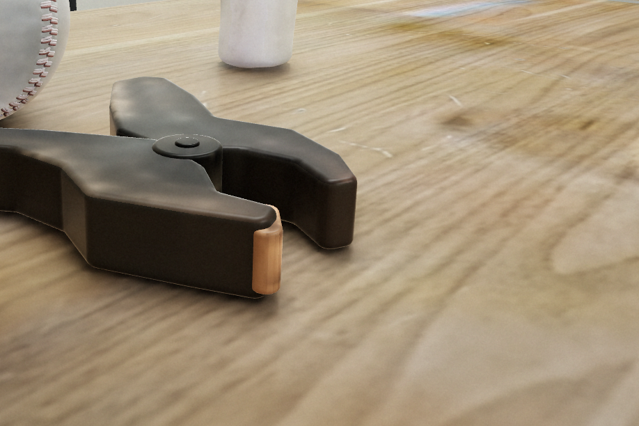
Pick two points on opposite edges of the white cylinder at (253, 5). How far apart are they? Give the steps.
True span: about 3.4 cm
Edges: (220, 5), (297, 7)
Apparent span = sqrt((297 - 220)^2 + (7 - 5)^2) = 77 px
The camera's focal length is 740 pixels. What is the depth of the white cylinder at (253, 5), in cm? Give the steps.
Distance from the camera = focal length * true span / apparent span = 740 * 3.4 / 77 = 32.7 cm
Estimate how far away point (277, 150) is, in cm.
17.6
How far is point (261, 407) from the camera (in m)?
0.114
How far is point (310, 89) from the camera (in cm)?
29.9
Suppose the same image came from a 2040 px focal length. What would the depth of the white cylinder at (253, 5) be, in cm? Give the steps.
Distance from the camera = focal length * true span / apparent span = 2040 * 3.4 / 77 = 90.1 cm
